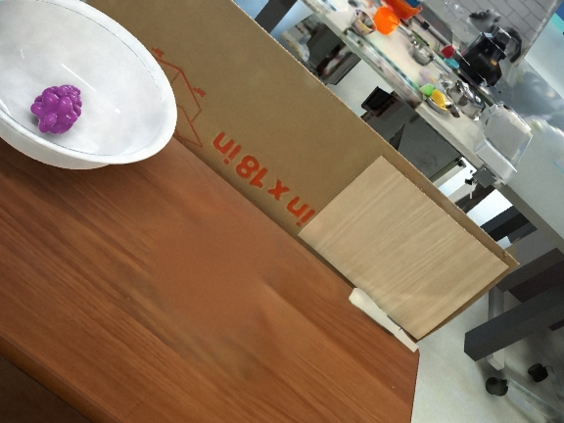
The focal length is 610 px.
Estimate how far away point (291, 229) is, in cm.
78.1
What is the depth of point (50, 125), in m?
0.546
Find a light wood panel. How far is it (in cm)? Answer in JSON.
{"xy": [396, 258], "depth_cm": 76.2}
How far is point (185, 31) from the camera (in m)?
0.696
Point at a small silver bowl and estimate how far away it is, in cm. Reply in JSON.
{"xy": [365, 27], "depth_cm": 168.3}
